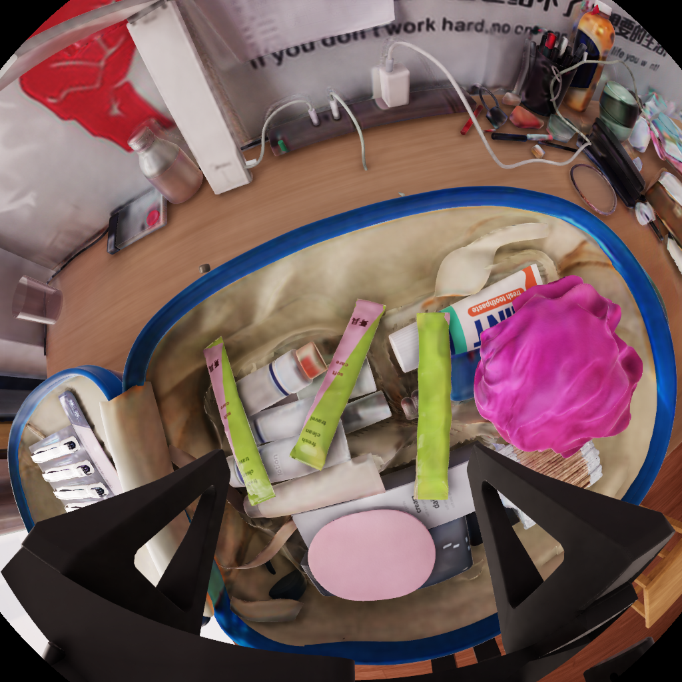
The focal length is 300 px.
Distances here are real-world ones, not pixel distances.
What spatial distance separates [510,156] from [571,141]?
145 mm

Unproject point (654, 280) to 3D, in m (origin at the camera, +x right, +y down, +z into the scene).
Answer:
(0.432, -0.083, 0.245)

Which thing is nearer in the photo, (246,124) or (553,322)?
(553,322)

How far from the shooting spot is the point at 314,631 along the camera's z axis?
170 mm

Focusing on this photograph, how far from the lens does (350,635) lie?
163mm

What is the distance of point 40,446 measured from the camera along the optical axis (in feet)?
0.861

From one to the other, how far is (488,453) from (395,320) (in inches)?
7.04

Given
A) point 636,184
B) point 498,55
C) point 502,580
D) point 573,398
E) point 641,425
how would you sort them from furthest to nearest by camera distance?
point 498,55
point 636,184
point 641,425
point 573,398
point 502,580

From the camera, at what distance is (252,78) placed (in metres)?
0.257

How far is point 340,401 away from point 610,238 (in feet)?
0.813

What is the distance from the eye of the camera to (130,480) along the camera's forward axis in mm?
161

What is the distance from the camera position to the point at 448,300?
0.829 feet

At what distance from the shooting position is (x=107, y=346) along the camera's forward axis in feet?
1.093

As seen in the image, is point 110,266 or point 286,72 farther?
point 110,266

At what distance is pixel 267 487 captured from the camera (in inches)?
7.49

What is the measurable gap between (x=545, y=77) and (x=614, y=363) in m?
0.417

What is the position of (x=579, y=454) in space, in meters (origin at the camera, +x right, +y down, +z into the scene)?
(0.188, 0.090, 0.172)
